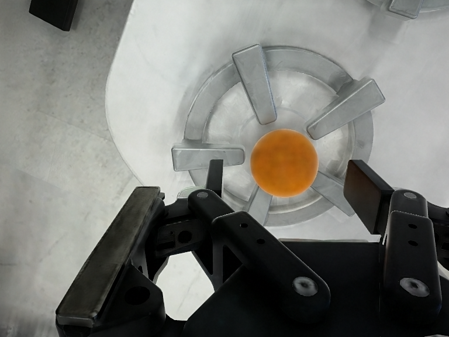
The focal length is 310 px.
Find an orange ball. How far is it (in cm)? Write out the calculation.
Position in the image: (277, 172)
Opposite edges: (260, 139), (308, 187)
Apparent size = sqrt((308 - 260)**2 + (187 - 139)**2) = 68 px
Actual size ~ 4.1 cm
Distance = focal length * actual size / apparent size = 310 * 4.1 / 68 = 18.7 cm
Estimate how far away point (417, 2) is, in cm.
16.3
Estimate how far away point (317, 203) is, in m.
0.232
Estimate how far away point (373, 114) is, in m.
0.215
